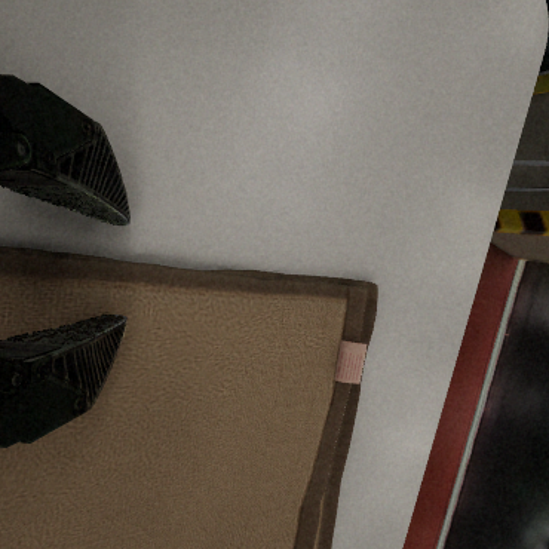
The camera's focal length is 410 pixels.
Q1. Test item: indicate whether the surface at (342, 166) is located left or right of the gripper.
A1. right

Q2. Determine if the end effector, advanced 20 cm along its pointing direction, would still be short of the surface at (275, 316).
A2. nope

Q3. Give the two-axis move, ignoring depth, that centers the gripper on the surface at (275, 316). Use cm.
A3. right 6.8, down 2.8

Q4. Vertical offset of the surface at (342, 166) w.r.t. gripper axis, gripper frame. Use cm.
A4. up 7.5

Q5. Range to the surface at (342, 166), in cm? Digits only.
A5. 29.0

